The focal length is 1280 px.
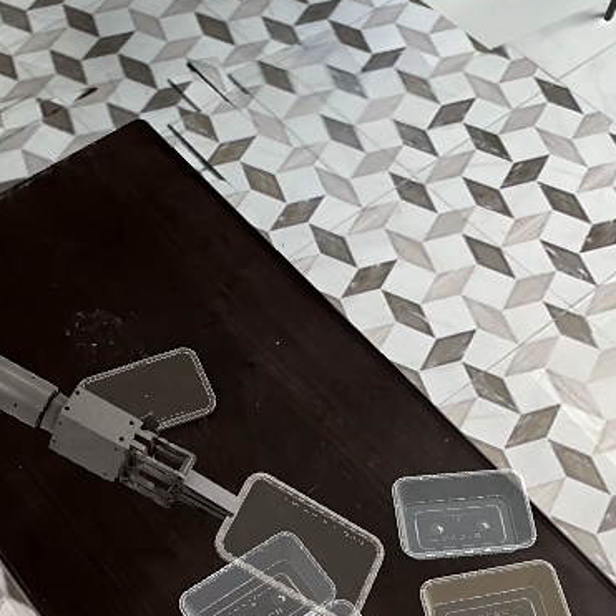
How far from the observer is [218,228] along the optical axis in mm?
1964

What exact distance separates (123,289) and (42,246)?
0.15m

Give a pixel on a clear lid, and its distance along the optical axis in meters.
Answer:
(296,567), 1.383 meters

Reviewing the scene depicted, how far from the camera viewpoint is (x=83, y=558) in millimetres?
1629

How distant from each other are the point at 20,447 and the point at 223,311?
353 millimetres

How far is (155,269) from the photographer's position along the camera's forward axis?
1913 millimetres

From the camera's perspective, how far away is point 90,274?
6.252ft

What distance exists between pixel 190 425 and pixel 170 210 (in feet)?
1.29

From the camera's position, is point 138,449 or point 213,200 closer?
point 138,449

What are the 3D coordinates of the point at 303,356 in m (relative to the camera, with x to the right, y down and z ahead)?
(-0.007, 0.069, 1.824)

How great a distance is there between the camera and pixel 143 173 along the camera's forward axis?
202.9 centimetres

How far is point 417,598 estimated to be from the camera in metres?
1.60

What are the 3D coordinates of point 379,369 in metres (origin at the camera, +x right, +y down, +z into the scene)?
(0.101, 0.087, 1.812)

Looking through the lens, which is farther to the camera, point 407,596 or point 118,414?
point 407,596

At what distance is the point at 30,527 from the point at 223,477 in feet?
0.85

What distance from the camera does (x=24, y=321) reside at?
1.85 m

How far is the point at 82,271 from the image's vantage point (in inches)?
75.16
